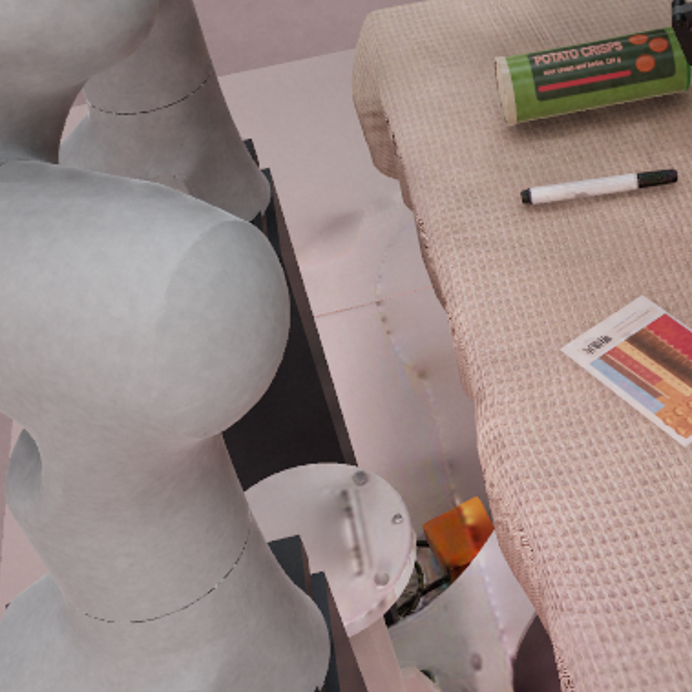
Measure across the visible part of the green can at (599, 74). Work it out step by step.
True size ≈ 6.2 cm
Edge pixels: (593, 42), (605, 105)
Size in pixels = √((605 - 593)² + (105 - 42)²) = 64 px
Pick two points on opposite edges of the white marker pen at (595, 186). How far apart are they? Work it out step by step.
True size ≈ 10.7 cm
Edge pixels: (522, 197), (637, 181)
Size in pixels = √((637 - 522)² + (197 - 181)²) = 116 px
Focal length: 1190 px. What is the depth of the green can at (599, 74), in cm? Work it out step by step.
Distance from the camera = focal length × true size / size in pixels = 1190 × 6.2 / 64 = 115.3 cm
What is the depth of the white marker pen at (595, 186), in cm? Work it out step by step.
Distance from the camera = focal length × true size / size in pixels = 1190 × 10.7 / 116 = 109.8 cm
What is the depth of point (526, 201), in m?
1.09
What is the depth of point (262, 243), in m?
0.50
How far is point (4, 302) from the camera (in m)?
0.47
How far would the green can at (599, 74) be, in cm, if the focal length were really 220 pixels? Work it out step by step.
Distance from the camera = focal length × true size / size in pixels = 220 × 6.2 / 64 = 21.3 cm
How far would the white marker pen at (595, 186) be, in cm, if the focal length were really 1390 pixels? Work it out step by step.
Distance from the camera = focal length × true size / size in pixels = 1390 × 10.7 / 116 = 128.2 cm
